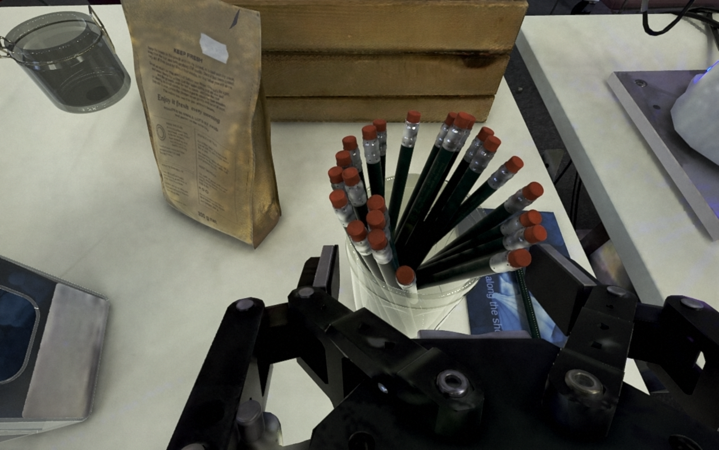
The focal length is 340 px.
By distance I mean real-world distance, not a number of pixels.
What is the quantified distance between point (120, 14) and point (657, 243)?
83.2 centimetres

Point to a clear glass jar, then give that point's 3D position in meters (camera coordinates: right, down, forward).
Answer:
[66,54], at (-0.331, -0.192, 0.389)

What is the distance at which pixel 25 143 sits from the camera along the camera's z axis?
42.0 cm

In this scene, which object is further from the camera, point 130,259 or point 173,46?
point 130,259

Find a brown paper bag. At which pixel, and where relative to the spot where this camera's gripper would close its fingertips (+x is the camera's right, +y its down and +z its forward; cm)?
[195, 144], offset (-17.0, -8.0, 11.8)

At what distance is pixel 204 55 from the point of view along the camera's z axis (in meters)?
0.246

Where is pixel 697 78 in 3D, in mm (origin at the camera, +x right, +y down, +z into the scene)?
(403, -175, 411)

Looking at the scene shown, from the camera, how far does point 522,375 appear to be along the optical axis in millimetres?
82

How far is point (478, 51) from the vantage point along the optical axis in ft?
1.190

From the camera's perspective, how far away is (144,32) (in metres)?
0.263

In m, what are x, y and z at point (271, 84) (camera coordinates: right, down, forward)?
(-0.102, -0.161, 0.395)

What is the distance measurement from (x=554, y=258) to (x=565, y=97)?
399mm

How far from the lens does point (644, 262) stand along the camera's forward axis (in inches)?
12.42

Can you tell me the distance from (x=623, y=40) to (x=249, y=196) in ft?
1.926

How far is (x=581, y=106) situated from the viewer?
43.1 cm

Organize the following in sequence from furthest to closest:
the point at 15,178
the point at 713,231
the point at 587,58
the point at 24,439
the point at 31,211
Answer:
the point at 587,58
the point at 15,178
the point at 31,211
the point at 713,231
the point at 24,439

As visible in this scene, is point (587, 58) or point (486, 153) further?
point (587, 58)

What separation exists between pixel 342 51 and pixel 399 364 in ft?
1.197

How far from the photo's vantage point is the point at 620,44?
505 mm
